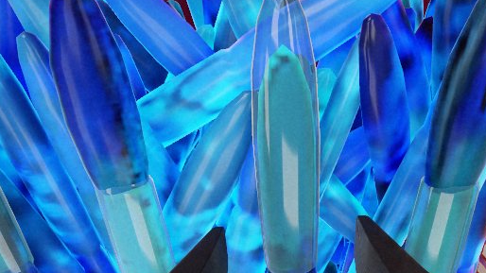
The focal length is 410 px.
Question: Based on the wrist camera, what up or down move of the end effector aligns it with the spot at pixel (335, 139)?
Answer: up by 1.1 inches

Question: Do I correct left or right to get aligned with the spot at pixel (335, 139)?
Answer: right

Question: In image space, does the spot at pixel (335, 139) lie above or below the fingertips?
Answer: above

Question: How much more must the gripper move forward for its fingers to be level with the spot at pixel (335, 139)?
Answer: 0.2 inches

